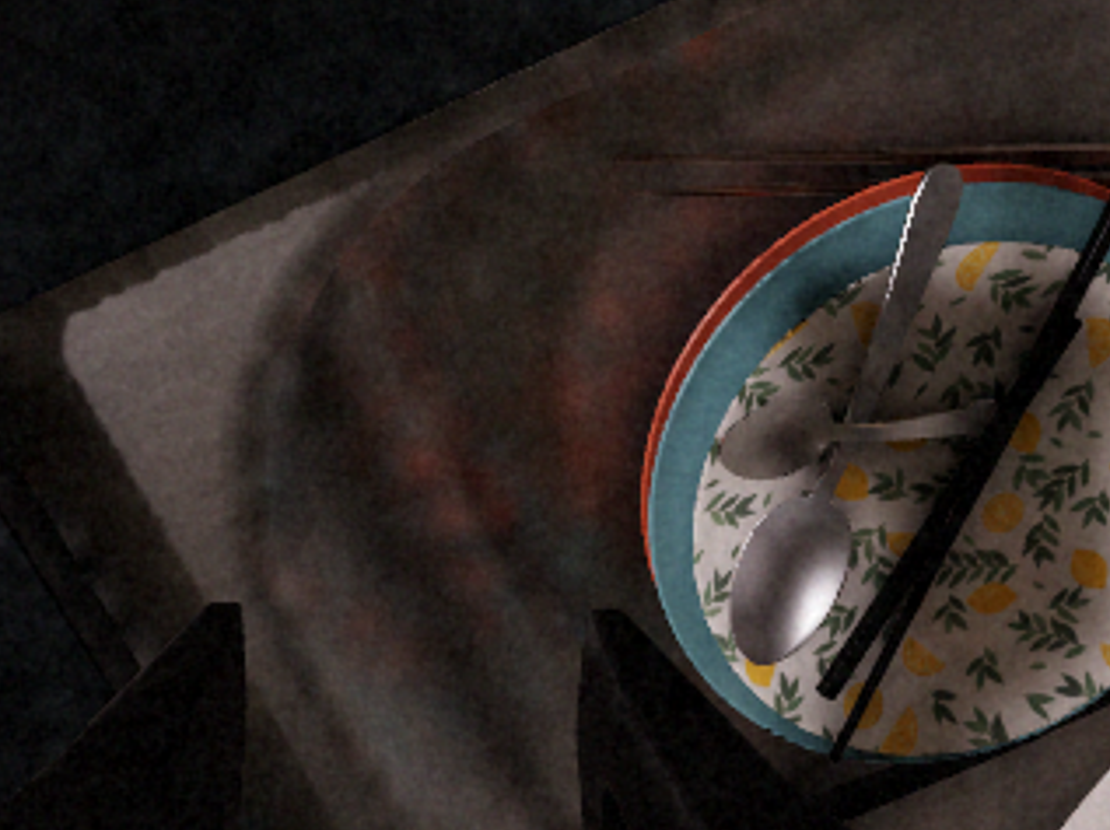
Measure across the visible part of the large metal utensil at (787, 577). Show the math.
Physical size ≈ 8.9 cm
Endpoints: (748, 657), (856, 441)
Size in pixels = √((856 − 748)² + (657 − 441)²) = 241 px
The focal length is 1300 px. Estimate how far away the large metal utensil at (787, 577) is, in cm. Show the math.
Distance = focal length × physical size ÷ size in pixels = 1300 × 8.9 ÷ 241 = 48.0 cm
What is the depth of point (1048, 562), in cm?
48.4
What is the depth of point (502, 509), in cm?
47.3
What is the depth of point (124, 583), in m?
0.240
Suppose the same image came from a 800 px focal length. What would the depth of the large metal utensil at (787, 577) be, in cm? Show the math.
Distance = focal length × physical size ÷ size in pixels = 800 × 8.9 ÷ 241 = 29.5 cm
